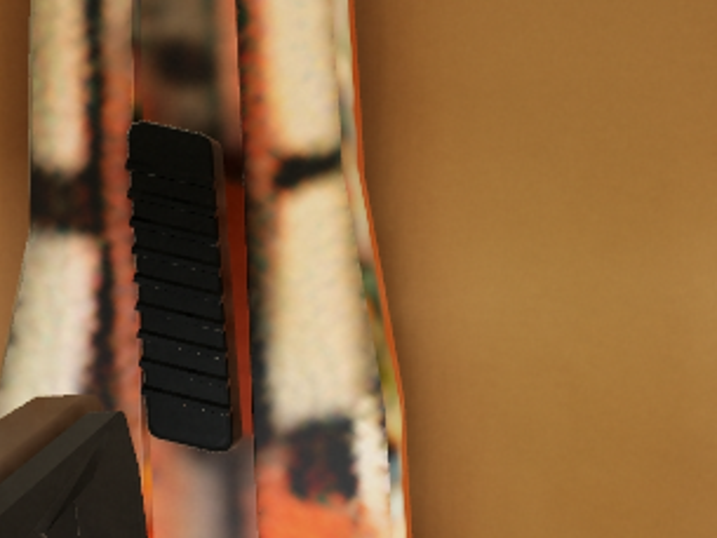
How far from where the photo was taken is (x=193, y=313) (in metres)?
0.137

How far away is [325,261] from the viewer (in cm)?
13.8

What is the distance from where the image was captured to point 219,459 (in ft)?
0.466

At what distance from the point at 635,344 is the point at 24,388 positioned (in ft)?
0.235

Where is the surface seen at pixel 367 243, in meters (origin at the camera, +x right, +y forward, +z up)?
(0.001, 0.139, 0.003)

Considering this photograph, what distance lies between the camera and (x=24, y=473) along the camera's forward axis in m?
0.065

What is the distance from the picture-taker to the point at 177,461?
143 mm

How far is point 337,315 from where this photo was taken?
0.138 metres

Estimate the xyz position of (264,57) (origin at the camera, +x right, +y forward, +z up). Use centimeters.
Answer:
(-1.0, 13.9, 2.3)

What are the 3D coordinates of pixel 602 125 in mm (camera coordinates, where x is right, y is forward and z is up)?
(30, 147, 17)

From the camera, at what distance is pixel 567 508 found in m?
0.147

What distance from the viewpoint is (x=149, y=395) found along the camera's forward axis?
137 millimetres

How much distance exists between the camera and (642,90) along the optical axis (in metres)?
0.146
